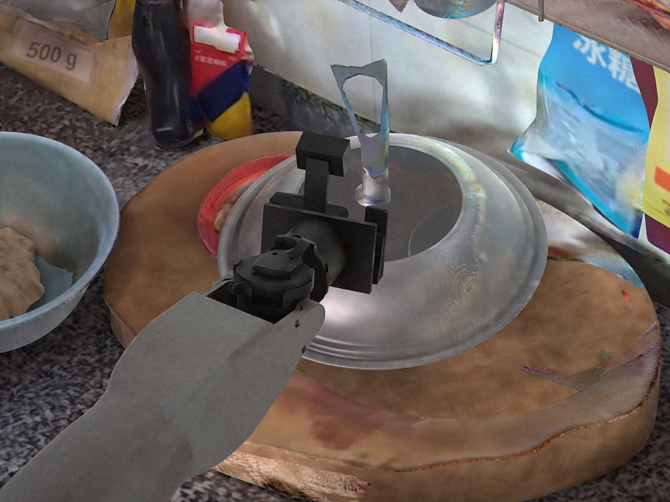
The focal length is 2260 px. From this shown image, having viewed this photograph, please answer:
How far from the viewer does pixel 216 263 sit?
224.3cm

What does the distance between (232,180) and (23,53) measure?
1.316ft

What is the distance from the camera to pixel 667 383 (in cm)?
220.2

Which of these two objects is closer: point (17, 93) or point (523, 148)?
point (523, 148)

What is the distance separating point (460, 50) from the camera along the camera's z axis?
6.556 feet

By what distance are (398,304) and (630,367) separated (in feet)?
0.751

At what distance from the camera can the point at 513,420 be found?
207.8cm

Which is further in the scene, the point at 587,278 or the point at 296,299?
the point at 587,278

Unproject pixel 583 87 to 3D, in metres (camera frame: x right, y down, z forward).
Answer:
(0.228, -0.150, 2.075)

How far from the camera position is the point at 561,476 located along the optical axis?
2.098m

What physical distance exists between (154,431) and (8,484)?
11.8 centimetres

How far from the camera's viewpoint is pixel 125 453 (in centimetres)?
171.4

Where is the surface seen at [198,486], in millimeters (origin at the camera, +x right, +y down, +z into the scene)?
(-129, 223, 2140)

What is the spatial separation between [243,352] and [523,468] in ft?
1.307

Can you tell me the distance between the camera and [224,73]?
2.405 m

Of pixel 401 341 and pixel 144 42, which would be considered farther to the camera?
pixel 144 42

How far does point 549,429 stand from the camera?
6.789ft
